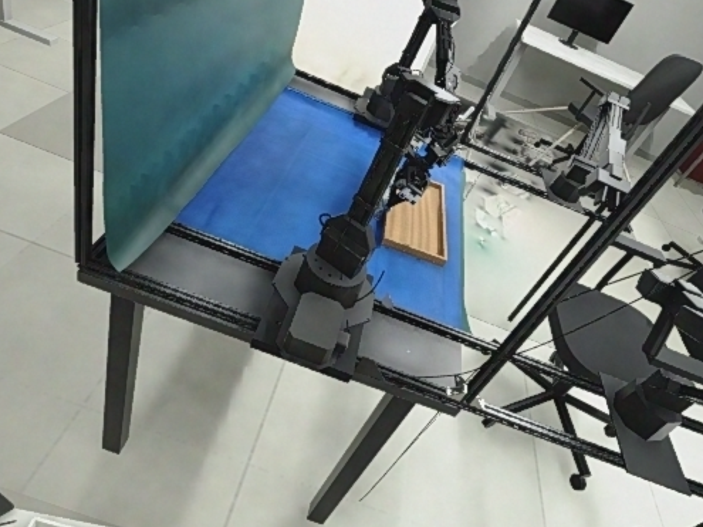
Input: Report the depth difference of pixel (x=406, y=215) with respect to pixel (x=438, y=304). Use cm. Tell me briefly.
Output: It's 21.3 cm farther away.
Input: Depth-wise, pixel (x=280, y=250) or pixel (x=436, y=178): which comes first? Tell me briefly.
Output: pixel (x=280, y=250)
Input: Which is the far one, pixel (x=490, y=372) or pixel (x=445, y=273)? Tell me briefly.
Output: Pixel (x=445, y=273).
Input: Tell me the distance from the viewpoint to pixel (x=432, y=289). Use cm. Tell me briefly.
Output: Roughly 117.5 cm from the viewpoint.
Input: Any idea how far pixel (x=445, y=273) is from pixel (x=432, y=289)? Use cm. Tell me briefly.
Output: About 8.4 cm.
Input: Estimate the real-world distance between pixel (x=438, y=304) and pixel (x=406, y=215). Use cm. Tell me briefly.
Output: Just about 31.5 cm.
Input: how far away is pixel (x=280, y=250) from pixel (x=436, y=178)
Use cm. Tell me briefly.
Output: roughly 70.7 cm
